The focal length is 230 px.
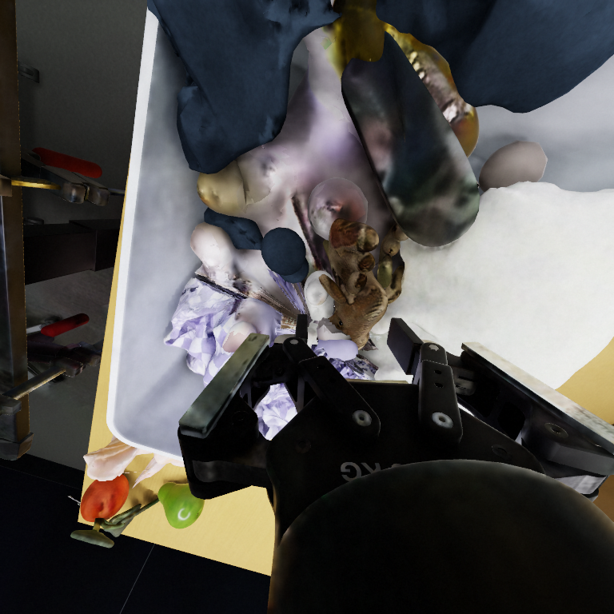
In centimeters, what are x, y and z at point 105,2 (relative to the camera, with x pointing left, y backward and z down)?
(66.6, -76.8, -100.3)

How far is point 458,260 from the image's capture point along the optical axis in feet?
0.562

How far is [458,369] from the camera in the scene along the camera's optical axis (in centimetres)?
11.8

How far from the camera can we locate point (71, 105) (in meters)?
0.875

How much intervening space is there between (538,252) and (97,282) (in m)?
1.527

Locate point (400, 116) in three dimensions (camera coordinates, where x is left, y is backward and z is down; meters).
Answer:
(-0.056, -0.139, -0.114)

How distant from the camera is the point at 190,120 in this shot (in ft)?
0.433

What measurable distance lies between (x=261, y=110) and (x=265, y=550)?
0.838 metres

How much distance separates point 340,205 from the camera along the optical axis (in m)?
0.159

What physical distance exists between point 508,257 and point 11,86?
16.23 inches

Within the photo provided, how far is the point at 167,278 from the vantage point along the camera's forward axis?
7.82 inches

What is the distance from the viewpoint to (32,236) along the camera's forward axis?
324 millimetres

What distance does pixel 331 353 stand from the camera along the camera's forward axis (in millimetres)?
195

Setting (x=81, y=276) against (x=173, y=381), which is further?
(x=81, y=276)

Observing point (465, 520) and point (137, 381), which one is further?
point (137, 381)

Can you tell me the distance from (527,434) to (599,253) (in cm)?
13.5

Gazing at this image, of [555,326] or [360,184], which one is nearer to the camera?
[555,326]

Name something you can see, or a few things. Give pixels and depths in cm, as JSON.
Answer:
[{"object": "green pear", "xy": [174, 502], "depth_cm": 43.6}, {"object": "brown lumpy figurine", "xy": [353, 253], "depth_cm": 14.9}, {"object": "round red produce", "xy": [97, 495], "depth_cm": 42.5}]
